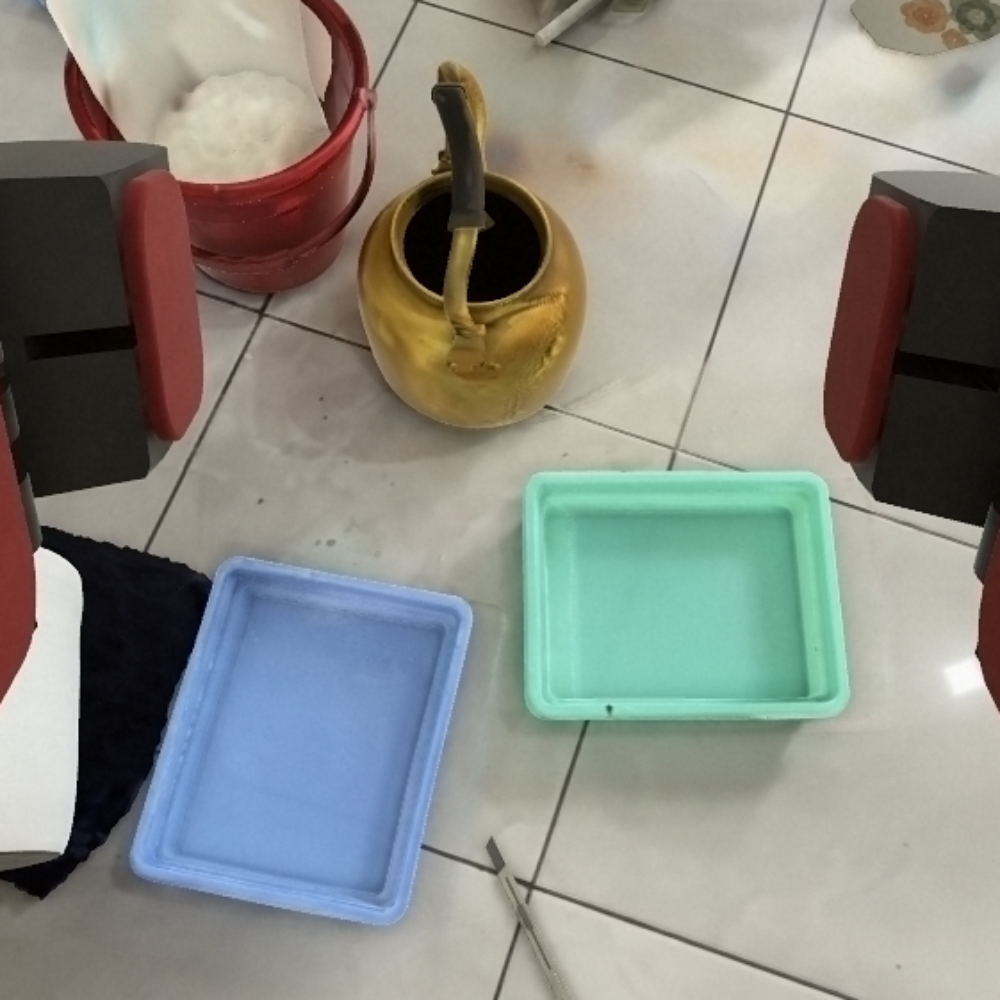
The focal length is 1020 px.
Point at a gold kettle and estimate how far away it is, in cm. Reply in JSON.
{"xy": [464, 282], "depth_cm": 73.1}
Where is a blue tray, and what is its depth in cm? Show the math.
Position in the image: (332, 765)
Opposite edges: (263, 903), (338, 575)
Span in the image = √((338 - 263)² + (903 - 575)²) = 336 px
Physical span ≈ 26.7 cm
Depth = focal length · physical span / span in the image = 1020 · 26.7 / 336 = 81.1 cm
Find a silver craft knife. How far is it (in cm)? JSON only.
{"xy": [560, 986], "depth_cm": 79.0}
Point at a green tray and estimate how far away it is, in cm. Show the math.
Position in the image: (674, 558)
Opposite edges: (524, 595), (839, 595)
Span in the image = 839 - 524 = 315 px
Physical span ≈ 26.8 cm
Depth = focal length · physical span / span in the image = 1020 · 26.8 / 315 = 86.8 cm
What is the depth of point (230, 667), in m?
0.858
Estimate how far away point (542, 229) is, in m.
0.828
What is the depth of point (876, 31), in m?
1.097
